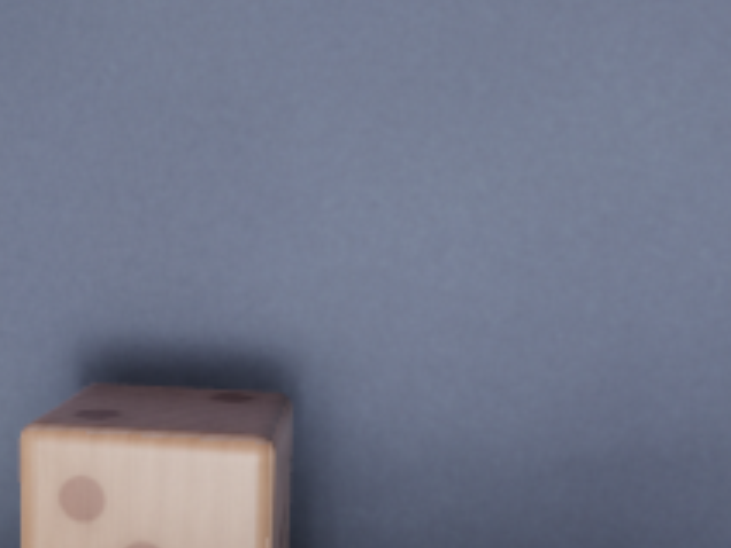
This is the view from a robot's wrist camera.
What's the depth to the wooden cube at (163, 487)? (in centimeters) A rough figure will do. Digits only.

10

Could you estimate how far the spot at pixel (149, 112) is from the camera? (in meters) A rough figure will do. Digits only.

0.13

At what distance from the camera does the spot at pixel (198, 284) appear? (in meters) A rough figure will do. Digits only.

0.13

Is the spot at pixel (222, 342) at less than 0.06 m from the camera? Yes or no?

No

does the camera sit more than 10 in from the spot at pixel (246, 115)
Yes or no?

No

